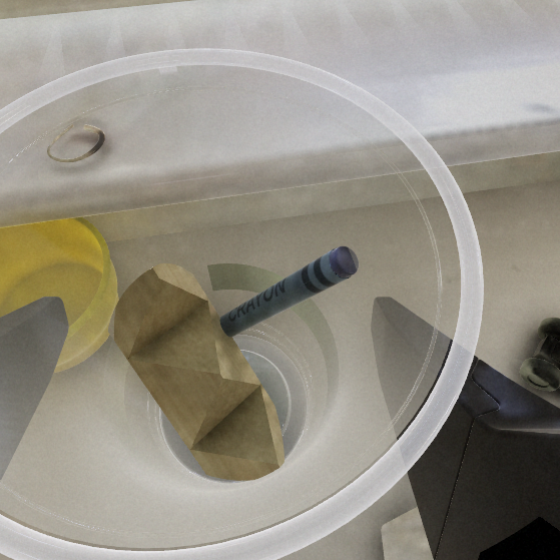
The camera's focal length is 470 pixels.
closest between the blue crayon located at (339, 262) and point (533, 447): point (533, 447)
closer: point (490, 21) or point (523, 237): point (490, 21)
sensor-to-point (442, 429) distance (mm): 82
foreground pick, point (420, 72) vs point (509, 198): point (420, 72)
